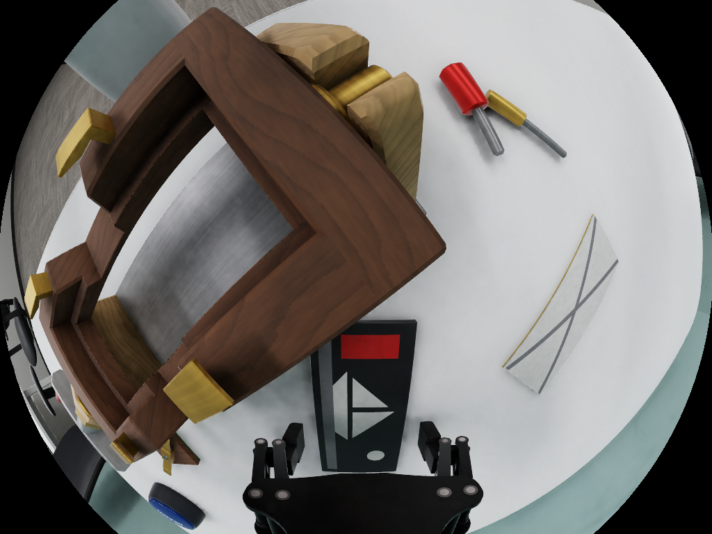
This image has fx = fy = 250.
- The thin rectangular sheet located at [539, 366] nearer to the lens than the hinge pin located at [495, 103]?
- No.
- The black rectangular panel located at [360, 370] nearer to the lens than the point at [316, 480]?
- No.
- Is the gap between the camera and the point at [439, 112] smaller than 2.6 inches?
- No.
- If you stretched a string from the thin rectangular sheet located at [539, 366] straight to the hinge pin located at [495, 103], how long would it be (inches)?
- Roughly 6.6 inches.
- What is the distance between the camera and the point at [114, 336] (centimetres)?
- Roughly 9.5 centimetres.
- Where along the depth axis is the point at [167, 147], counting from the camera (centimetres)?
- Roughly 5.1 centimetres.
